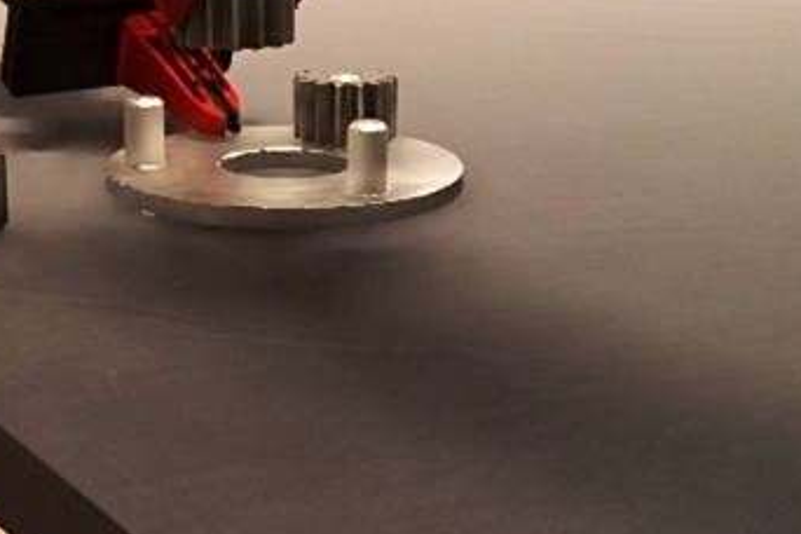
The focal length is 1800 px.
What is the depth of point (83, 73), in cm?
77.6
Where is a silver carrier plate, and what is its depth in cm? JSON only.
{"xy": [392, 186], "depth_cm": 66.2}
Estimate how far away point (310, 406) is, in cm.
46.6
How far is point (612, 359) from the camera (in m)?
0.51
